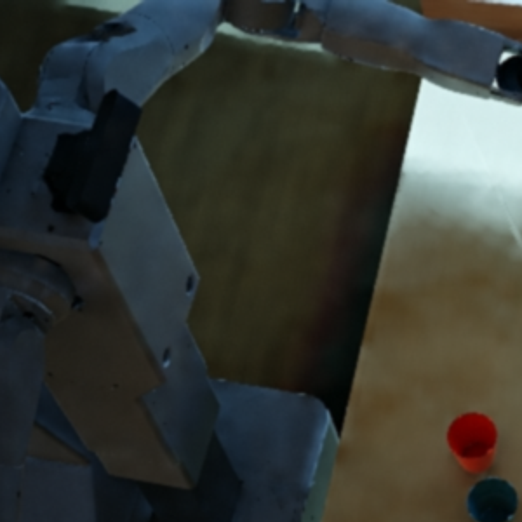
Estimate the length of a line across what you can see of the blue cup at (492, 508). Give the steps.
True size ≈ 7.3 cm
Endpoints: (468, 508), (516, 508)
Size in pixels = 516 - 468 = 48 px
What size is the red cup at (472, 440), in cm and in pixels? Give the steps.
True size ≈ 9.4 cm
Endpoints: (472, 412), (472, 472)
Size in pixels = 472 - 412 = 60 px
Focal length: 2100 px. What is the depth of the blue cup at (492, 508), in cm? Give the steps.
Depth = focal length · true size / size in pixels = 2100 · 7.3 / 48 = 319.4 cm
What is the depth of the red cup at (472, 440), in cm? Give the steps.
Depth = focal length · true size / size in pixels = 2100 · 9.4 / 60 = 329.0 cm
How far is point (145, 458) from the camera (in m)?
3.374
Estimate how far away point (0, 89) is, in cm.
272.9
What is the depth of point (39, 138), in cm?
277.6
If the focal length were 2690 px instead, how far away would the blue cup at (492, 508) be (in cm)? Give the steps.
Depth = focal length · true size / size in pixels = 2690 · 7.3 / 48 = 409.1 cm
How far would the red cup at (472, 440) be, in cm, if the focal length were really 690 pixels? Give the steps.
Depth = focal length · true size / size in pixels = 690 · 9.4 / 60 = 108.1 cm
